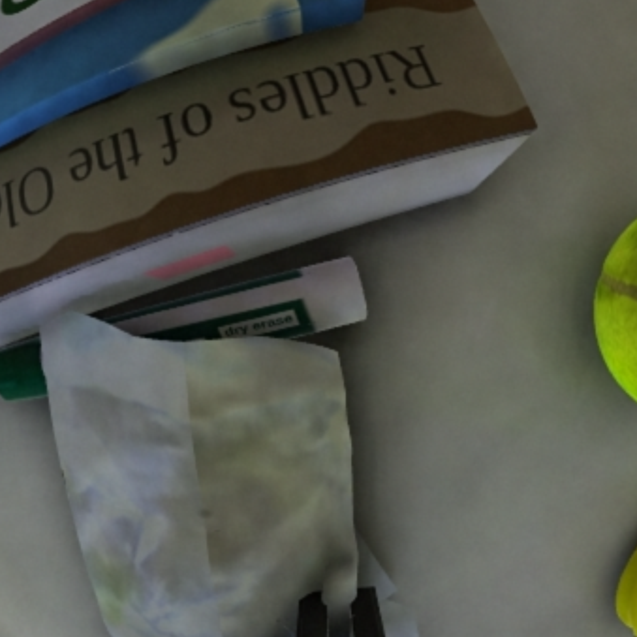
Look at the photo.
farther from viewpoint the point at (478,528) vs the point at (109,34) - The point at (478,528).
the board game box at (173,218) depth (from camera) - 3.4 inches.
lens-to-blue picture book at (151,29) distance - 3.0 inches.
